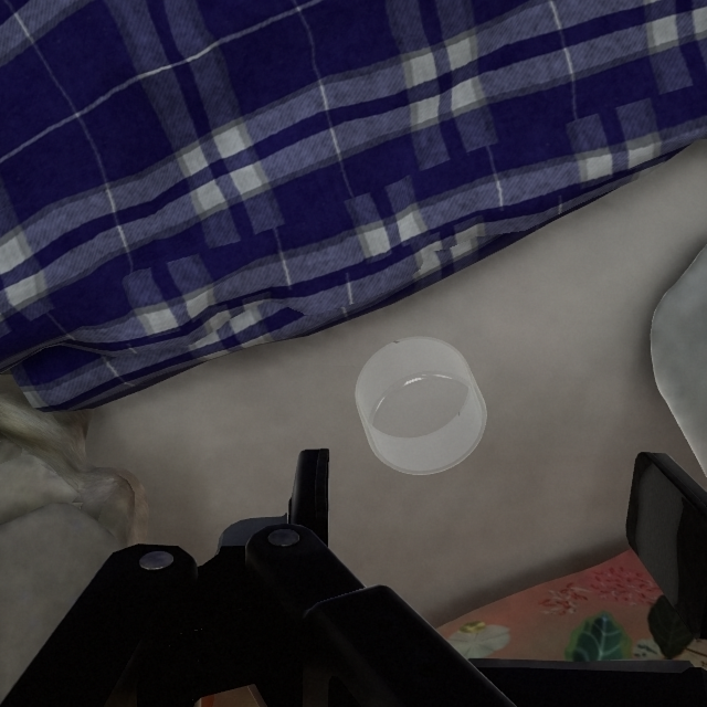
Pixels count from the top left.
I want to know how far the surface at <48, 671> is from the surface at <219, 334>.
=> Best guess: 0.144 m.
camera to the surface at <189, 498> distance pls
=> 0.295 m or so.
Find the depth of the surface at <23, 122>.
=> It's 0.182 m away.
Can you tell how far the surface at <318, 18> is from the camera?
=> It's about 0.204 m away.
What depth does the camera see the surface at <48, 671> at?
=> The camera is 0.086 m from the surface at <48, 671>.
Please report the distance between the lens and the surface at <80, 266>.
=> 0.194 m, roughly.
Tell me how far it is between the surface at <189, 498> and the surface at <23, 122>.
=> 0.162 m or so.
